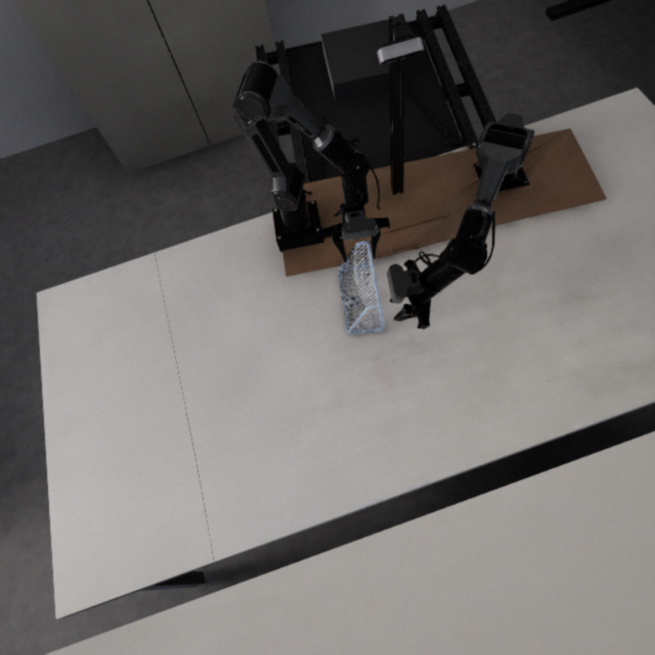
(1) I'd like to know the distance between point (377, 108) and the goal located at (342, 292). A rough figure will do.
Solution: 2 feet
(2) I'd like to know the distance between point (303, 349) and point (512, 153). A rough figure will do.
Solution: 2 feet
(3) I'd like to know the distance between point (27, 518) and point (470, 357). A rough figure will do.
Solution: 6 feet
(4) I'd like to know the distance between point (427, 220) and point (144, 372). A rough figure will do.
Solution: 3 feet
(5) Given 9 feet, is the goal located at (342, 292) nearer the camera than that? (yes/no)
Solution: yes
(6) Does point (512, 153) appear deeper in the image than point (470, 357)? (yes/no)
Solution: no
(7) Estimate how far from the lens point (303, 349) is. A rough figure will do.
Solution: 4 feet
